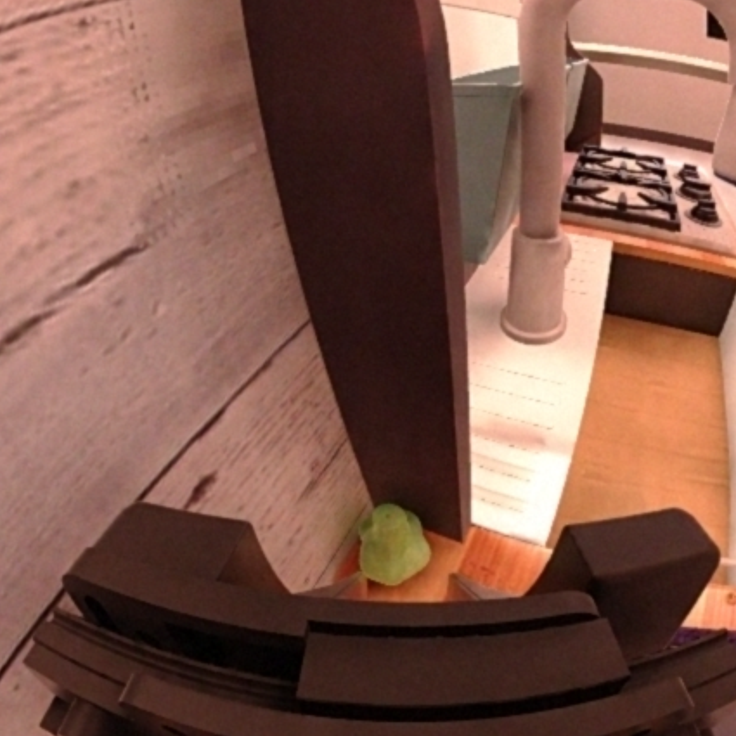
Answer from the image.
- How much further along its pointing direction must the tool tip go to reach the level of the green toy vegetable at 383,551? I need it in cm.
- Approx. 1.8 cm.
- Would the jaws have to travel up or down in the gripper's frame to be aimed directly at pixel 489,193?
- To aim directly at pixel 489,193, the end effector must shift, in its own frame, up.
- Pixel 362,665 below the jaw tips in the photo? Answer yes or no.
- Yes.
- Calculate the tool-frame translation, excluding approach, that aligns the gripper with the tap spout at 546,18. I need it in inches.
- Go 2.8 in to the right and 9.2 in up.
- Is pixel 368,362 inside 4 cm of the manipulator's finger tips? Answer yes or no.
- No.
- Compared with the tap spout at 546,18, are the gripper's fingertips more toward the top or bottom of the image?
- The gripper's fingertips are closer to the bottom edge than the tap spout at 546,18.
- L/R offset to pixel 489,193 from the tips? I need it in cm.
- 4.9 cm to the right, more or less.
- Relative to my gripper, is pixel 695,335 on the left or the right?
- Right, as far as I can tell.
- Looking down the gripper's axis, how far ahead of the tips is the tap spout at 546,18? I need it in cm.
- About 9.3 cm.
